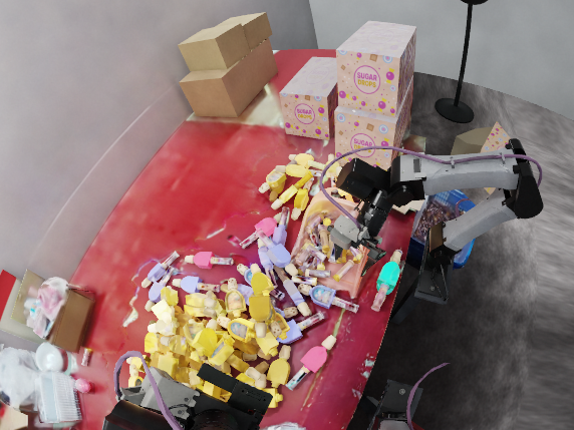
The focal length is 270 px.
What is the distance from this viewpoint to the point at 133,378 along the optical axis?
59.6 centimetres

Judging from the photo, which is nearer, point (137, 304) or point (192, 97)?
point (137, 304)

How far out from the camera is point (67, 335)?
2.253 ft

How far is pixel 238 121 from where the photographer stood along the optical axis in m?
1.264

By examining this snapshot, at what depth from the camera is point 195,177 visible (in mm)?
1092

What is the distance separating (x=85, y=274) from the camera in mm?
928

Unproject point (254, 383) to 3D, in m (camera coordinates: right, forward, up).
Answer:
(-0.077, 0.572, -0.417)

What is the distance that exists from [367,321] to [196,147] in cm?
105.3

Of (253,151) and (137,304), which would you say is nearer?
(137,304)

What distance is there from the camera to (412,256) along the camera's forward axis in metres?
1.294

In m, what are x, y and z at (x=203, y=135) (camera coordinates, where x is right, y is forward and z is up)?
(-0.415, 1.264, 0.400)

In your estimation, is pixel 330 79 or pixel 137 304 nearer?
pixel 137 304

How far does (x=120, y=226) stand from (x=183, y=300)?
531 millimetres

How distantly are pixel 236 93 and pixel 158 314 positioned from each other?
1.053 meters

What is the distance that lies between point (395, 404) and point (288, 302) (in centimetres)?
40.2

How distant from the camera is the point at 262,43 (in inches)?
50.74

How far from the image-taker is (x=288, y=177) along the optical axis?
0.978 metres

